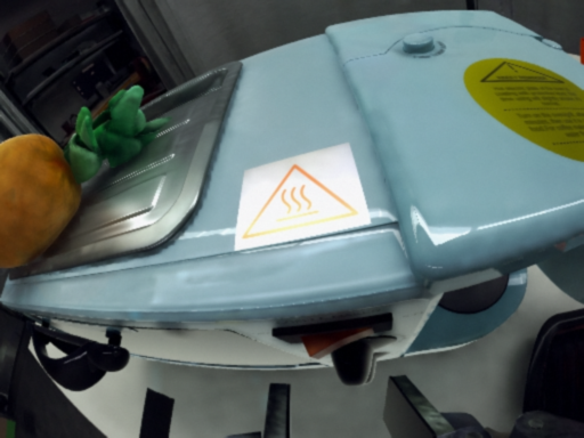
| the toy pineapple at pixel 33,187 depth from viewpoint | 9.8 cm |
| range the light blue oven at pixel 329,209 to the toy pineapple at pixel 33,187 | 15.9 cm |
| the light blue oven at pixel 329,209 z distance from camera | 6.5 cm |
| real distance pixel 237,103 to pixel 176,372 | 29.6 cm |
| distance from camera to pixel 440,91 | 7.1 cm |
